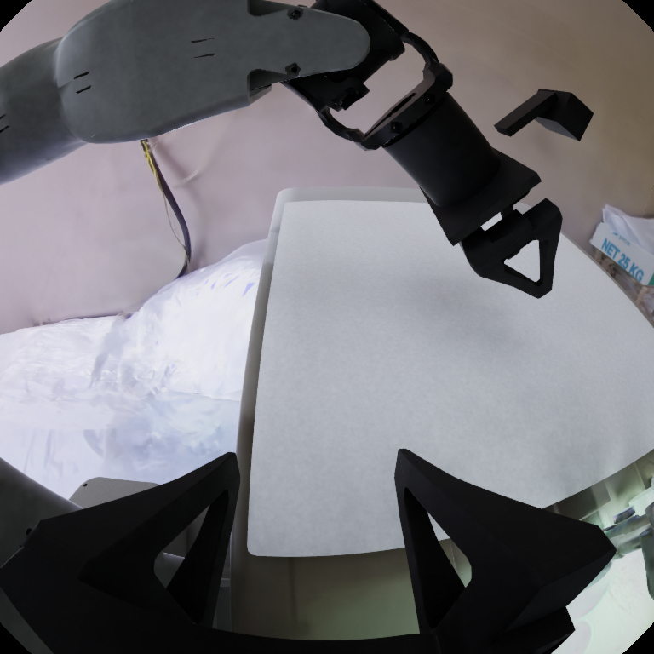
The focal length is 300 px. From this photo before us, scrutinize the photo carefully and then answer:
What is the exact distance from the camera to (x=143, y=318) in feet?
3.55

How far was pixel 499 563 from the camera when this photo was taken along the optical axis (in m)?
0.03

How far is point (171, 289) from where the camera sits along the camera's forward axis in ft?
3.65

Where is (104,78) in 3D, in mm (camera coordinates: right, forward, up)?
(-116, 89, 129)

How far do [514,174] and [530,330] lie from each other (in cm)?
14.8

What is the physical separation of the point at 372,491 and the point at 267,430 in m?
0.07

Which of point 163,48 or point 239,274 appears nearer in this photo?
point 163,48

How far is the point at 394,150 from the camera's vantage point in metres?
0.15

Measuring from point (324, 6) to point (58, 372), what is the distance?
5.313ft

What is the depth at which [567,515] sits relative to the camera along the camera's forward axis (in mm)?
118

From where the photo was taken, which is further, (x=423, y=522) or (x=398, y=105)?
(x=398, y=105)

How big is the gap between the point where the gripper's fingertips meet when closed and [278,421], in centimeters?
7.2

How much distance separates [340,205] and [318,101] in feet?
0.89

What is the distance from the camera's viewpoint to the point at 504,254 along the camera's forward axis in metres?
0.15

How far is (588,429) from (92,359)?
60.44 inches

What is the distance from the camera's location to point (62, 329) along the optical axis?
3.708ft

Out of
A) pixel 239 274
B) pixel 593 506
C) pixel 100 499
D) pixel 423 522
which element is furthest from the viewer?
pixel 239 274

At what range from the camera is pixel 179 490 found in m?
0.06

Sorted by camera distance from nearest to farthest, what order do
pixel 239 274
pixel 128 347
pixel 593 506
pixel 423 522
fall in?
pixel 423 522, pixel 593 506, pixel 239 274, pixel 128 347

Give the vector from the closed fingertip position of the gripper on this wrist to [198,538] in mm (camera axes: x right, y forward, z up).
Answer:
(-37, -27, -17)

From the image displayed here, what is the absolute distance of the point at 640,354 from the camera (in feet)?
0.65

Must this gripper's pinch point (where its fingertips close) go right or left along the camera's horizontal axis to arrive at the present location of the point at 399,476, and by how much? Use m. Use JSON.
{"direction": "right", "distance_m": 0.029}

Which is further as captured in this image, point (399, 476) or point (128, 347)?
point (128, 347)

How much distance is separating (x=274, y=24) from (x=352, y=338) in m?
0.20

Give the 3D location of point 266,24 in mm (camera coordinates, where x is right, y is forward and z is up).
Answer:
(-27, 85, 135)

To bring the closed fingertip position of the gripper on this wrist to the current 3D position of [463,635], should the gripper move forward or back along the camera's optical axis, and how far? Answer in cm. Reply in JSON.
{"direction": "back", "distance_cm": 6.8}

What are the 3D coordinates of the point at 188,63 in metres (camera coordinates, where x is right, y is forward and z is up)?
(-0.066, 0.095, 0.125)
